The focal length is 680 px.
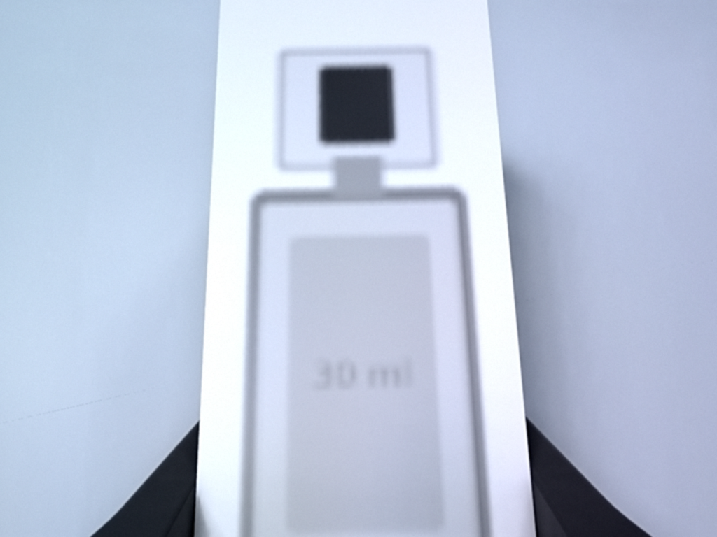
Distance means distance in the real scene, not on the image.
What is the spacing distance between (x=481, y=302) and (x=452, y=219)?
0.012 meters

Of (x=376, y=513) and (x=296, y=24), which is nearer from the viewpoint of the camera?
(x=376, y=513)

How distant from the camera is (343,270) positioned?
0.092m

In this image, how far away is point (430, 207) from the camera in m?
0.095

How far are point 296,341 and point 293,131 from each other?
3.1 cm

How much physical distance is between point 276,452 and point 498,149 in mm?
52

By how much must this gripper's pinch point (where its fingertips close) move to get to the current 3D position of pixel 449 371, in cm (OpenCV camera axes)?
(1.1, -1.3, -2.4)

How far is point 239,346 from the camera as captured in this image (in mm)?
89

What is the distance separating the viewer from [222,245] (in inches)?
3.66

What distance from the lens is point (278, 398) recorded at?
0.285 feet

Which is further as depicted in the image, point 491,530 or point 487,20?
point 487,20

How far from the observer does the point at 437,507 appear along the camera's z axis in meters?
0.083

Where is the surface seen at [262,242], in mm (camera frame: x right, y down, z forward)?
(-13, -3, 93)

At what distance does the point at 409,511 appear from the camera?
8.3 cm

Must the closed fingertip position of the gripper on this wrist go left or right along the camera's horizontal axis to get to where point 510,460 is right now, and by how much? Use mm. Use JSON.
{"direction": "right", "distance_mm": 18}

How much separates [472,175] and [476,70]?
1.7cm

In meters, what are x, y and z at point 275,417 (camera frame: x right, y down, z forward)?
(-0.010, 0.019, 0.086)

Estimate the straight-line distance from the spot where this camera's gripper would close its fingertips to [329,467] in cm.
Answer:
2.8

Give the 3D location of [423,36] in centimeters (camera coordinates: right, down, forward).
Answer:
(1.0, -3.5, 10.3)

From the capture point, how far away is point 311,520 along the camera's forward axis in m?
0.082

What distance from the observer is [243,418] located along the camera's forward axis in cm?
8.6

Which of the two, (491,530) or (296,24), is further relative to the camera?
(296,24)

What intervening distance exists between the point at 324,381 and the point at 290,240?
20 mm

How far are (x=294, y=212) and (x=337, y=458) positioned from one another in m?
0.033
